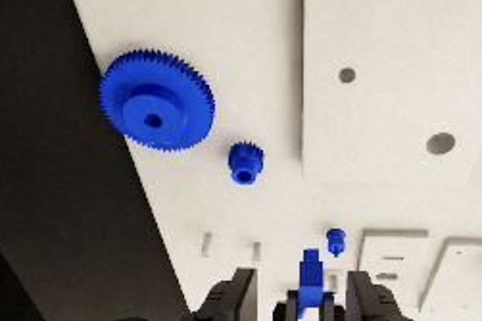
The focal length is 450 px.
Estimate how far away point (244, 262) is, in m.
0.384
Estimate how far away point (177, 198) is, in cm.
32.4
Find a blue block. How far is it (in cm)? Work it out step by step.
Position in the image: (313, 271)
Endpoints: (311, 248), (311, 307)
Span in the image = 307 - 248 = 59 px
Actual span ≈ 3.1 cm
Depth = focal length × actual span / span in the image = 450 × 3.1 / 59 = 23.6 cm
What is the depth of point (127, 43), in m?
0.233
